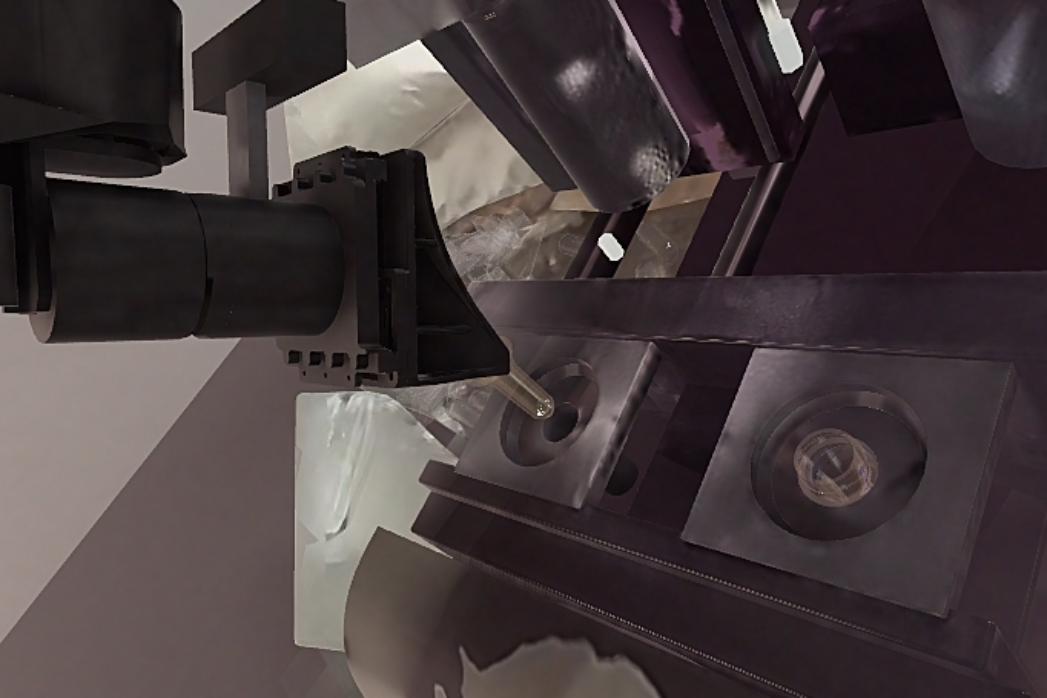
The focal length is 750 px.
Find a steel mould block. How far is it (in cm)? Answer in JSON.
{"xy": [944, 448], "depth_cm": 27.0}
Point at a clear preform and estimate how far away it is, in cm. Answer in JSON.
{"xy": [851, 471], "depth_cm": 28.7}
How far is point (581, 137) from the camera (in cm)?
45.7
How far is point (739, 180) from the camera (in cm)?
84.5
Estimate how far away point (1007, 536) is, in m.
0.317
